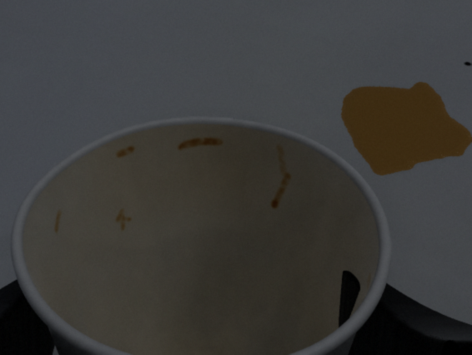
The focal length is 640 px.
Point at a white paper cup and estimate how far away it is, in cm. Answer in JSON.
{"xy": [133, 241], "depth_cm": 19.3}
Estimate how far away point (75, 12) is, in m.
0.456
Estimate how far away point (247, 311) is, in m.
0.213
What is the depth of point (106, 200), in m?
0.180
